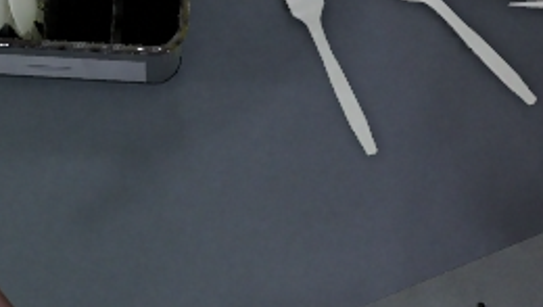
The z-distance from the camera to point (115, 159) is 0.69 m.
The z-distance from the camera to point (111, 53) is 0.57 m.
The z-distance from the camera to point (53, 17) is 0.60 m.
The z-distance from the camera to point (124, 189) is 0.69 m.
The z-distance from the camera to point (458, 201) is 0.73 m.
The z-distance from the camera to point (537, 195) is 0.73 m.
